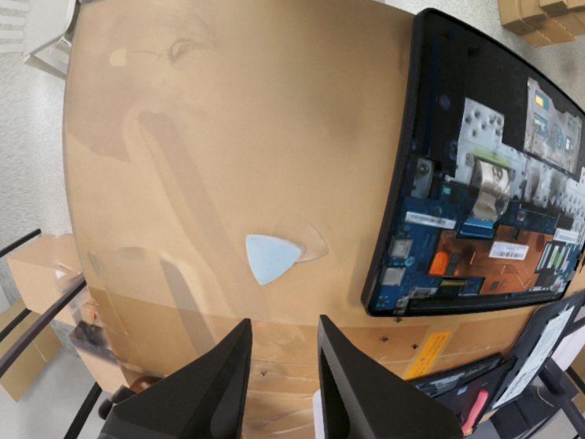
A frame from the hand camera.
**What distance is the open black laptop at (x=479, y=194) from the camera at, in inches?**
The camera is 5 inches from the open black laptop at (x=479, y=194).

**i need the depth for the light blue triangular pick at (x=263, y=251)
(Unit: inches)**
I'd say 6 inches.

**By how much does the camera's distance to the white plastic chair at (x=58, y=49) exceed its distance to point (x=451, y=90), in inches?**
Roughly 19 inches.

